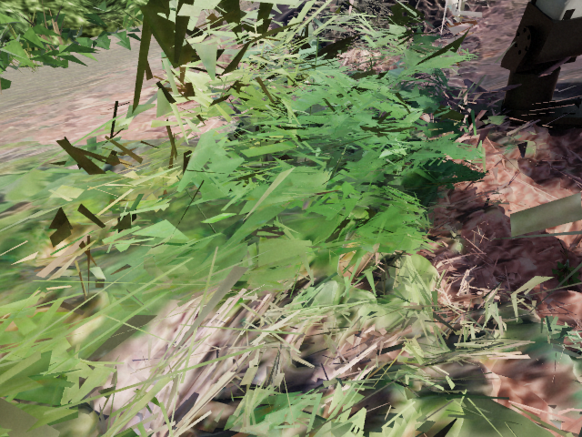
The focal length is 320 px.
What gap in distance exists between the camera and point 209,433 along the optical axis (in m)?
0.239

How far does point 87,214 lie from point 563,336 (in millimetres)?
386

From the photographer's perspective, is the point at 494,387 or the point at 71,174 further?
the point at 71,174

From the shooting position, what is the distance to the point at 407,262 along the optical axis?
31.0 centimetres

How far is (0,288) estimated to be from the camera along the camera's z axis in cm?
35.0

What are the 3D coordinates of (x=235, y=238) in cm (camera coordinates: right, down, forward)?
(-3.8, 1.4, 22.7)

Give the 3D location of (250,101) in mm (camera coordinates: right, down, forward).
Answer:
(-39, -113, 311)

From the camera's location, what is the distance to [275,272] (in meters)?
0.254

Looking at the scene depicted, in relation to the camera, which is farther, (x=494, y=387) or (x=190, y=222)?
(x=190, y=222)

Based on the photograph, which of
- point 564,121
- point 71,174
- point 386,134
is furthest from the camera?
point 71,174

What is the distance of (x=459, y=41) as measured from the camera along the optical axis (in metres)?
0.291

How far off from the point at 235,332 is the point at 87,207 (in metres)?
0.301

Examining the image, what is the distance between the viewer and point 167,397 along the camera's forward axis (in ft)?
0.831

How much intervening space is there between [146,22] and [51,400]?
0.747ft

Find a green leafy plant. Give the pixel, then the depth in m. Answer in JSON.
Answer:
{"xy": [368, 123], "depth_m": 0.224}

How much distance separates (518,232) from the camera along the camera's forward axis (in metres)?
0.215

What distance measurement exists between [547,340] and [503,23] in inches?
46.93

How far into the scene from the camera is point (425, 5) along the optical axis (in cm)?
120.0
